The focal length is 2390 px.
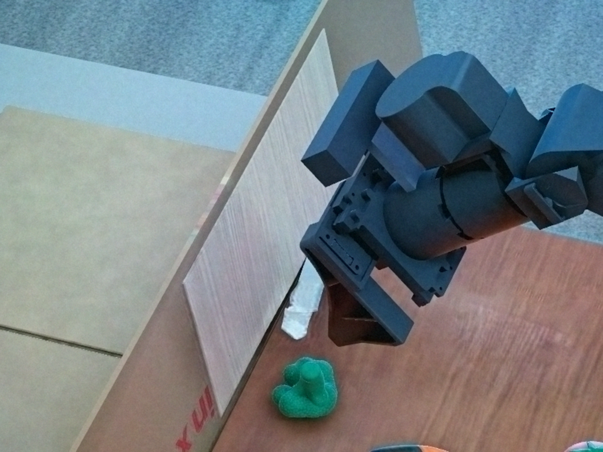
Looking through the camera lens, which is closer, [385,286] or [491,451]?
[491,451]

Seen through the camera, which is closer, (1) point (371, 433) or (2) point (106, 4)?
(1) point (371, 433)

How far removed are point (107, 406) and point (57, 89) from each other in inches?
28.05

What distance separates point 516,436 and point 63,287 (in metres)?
0.416

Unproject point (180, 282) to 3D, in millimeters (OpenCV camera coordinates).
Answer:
(-90, 42, 1774)

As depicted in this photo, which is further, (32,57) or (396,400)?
(32,57)

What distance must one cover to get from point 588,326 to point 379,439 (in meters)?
0.201

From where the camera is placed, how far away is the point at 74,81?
2348 millimetres

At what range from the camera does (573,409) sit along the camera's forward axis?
1.857 metres

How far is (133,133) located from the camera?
213.4 centimetres

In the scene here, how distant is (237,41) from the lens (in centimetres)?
336.9

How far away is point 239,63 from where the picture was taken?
3335 millimetres

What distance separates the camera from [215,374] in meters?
1.852

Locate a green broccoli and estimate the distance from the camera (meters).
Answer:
[311,385], 1.844 meters

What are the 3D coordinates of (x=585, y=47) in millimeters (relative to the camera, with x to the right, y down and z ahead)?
(393, -247, 3304)

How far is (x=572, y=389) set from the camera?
6.140 feet

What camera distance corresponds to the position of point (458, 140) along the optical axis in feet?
4.913

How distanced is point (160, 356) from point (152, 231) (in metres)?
0.301
